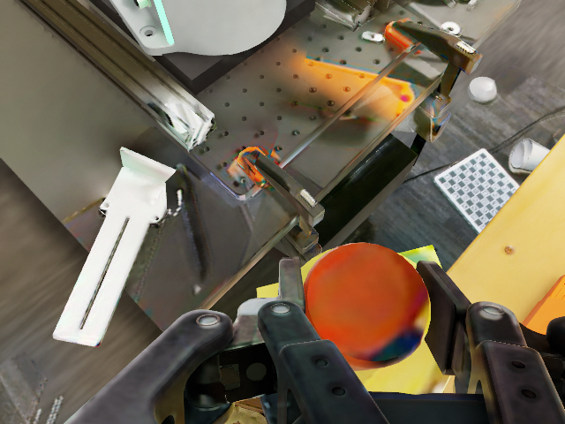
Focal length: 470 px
Q: Seen from the camera, which is farther off, the white bracket seen at (137,175) or pixel (244,309)? Tell me briefly.
A: The white bracket seen at (137,175) is further.
Q: please estimate depth for pixel (132,380)
Tell me briefly.
A: 94 mm from the camera.
Q: Which sits closer to the camera, pixel (465,212) or pixel (152,3), in this frame? Tell me briefly.
A: I'd say pixel (152,3).
Q: Pixel (426,303) farther than pixel (146,376) by? Tell me briefly.
A: Roughly 52 mm.
Q: Work out how far pixel (335,203) is from the camera's viewpoint. Tell me briefly.
A: Looks like 607 mm.
